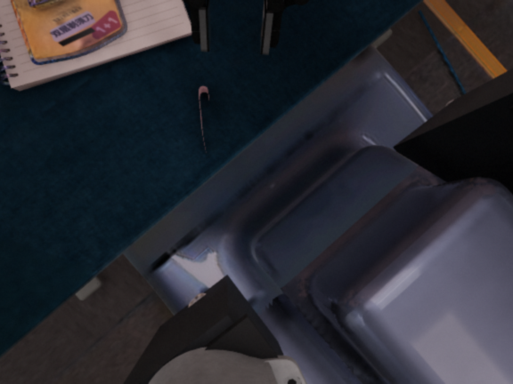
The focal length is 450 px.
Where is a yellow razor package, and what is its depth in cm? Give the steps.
Pixel: (79, 24)
Opposite edges: (21, 32), (125, 32)
Size in pixels = 125 - 21 = 104 px
Real size ≈ 9.6 cm
Depth = focal length * real size / size in pixels = 450 * 9.6 / 104 = 41.5 cm
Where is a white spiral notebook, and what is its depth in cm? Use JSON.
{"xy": [167, 18], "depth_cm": 43.6}
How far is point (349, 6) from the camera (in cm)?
45.2
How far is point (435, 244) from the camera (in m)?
0.41
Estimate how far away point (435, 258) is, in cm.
40.8
